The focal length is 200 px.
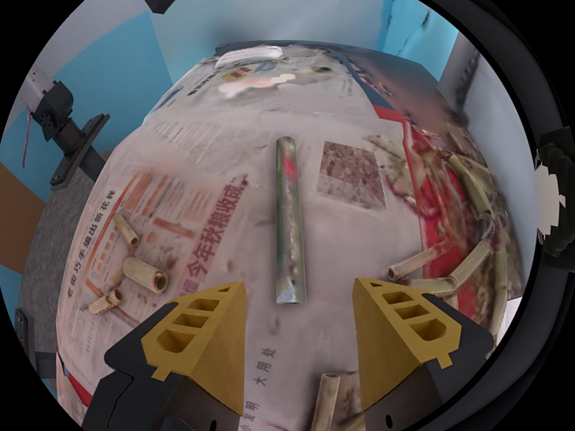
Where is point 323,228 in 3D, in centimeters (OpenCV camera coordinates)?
(3.2, 1.2, 17.9)

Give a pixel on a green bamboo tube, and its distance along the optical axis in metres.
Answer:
(286, 187), 0.174 metres

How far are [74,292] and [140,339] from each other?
252mm

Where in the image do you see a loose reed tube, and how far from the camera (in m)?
(126, 229), 0.167 m

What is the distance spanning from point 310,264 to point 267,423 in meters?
0.144

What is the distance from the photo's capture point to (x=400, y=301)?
70 mm

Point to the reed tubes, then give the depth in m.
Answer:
(326, 404), 0.100 m

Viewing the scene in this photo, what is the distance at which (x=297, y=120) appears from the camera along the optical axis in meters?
0.251

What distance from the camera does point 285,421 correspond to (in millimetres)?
102

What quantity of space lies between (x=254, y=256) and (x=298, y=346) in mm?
82

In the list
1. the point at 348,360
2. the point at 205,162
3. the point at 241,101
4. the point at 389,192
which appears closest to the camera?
the point at 348,360

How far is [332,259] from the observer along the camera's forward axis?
0.166m

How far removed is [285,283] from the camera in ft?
0.451

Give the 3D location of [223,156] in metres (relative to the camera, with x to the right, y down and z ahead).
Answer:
(-0.074, -0.069, 0.222)

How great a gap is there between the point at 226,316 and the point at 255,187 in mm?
152

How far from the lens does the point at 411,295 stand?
0.207 ft

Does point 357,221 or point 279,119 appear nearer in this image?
point 357,221

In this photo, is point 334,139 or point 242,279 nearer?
point 242,279

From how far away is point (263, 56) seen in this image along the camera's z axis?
1.195 ft

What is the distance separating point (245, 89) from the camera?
0.987 ft

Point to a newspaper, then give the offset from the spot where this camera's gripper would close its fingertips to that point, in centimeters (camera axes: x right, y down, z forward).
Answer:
(303, 84), offset (2.2, -26.2, 21.0)
